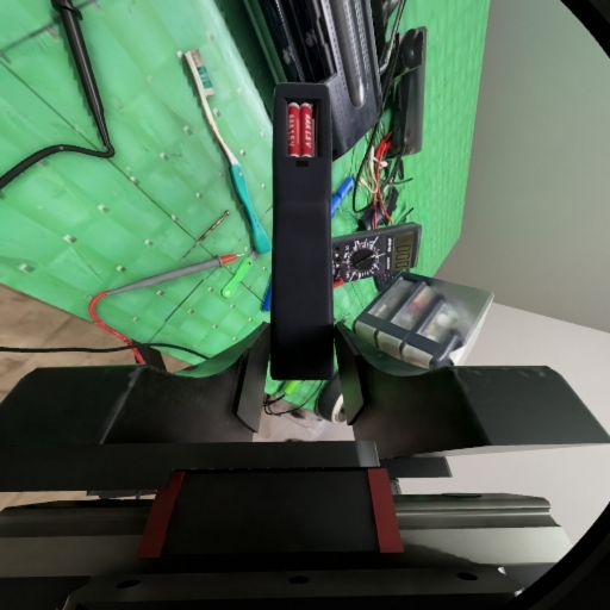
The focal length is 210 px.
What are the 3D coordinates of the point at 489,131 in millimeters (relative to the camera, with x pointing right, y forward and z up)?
(600, 675, 565)

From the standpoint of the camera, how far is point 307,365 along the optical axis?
145 millimetres

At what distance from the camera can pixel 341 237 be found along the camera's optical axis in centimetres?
35.9

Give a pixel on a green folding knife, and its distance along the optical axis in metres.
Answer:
(229, 291), 0.296 metres

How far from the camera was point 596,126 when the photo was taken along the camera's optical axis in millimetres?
543

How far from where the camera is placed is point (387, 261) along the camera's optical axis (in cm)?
38.0

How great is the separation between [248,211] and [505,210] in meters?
1.047

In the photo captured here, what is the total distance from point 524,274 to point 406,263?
999 mm

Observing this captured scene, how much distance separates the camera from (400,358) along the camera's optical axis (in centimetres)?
48.8

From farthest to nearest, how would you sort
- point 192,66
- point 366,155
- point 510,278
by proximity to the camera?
point 510,278
point 366,155
point 192,66

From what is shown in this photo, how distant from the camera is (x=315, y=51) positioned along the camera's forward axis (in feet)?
0.724

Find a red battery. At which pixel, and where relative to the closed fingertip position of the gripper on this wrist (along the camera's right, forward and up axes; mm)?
(304, 124), offset (2, 9, 146)

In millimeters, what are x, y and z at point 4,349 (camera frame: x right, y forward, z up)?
(-287, 198, -43)

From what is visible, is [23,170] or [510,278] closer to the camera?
[23,170]

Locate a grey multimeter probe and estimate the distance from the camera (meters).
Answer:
(186, 269), 0.244 meters

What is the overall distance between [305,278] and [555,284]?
1.325 m

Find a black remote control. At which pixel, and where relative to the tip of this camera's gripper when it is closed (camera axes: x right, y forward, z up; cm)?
(294, 205), offset (-0.5, 0.2, 8.2)

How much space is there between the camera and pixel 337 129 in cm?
25.1

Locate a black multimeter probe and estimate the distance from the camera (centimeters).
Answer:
[73,18], 14.3 centimeters

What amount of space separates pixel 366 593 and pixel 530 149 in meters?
1.070

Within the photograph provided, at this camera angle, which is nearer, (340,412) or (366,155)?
(366,155)

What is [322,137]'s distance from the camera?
150mm
